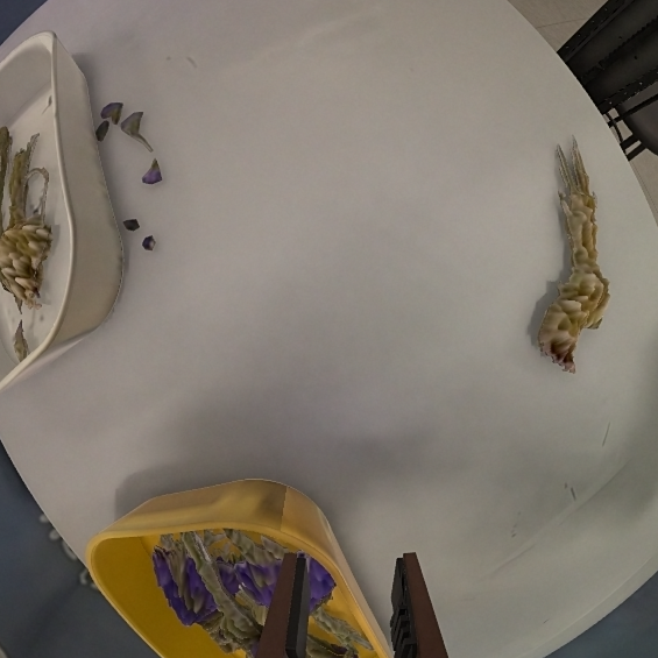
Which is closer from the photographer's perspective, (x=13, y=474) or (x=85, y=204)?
(x=85, y=204)

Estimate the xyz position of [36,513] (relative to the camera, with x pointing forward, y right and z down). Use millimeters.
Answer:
(198, -278, 167)

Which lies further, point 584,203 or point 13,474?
point 13,474

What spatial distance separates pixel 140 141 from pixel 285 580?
0.781ft

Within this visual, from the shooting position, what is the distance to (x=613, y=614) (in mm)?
200

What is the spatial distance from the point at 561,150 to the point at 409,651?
0.870 feet

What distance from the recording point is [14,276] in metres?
0.151

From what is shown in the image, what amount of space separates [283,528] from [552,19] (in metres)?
1.909

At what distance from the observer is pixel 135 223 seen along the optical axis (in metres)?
0.171

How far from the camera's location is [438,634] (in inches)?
2.41

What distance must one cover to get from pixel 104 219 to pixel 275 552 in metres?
0.215

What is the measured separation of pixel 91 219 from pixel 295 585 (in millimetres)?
182

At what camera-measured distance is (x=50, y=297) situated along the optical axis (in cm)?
17.6

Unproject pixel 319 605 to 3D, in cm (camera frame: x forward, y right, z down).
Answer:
(16.2, -0.8, 17.2)

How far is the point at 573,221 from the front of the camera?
0.521 feet

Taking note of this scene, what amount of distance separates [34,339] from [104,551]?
0.152 m

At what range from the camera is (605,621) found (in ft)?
0.656

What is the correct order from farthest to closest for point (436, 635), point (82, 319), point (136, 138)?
point (136, 138)
point (82, 319)
point (436, 635)

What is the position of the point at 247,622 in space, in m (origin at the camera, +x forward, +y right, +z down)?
(0.158, -0.057, 0.192)

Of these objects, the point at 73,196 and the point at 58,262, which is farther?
the point at 58,262

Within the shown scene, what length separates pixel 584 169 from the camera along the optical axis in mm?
161

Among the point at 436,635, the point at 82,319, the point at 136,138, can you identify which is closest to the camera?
the point at 436,635

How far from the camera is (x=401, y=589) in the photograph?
0.081m
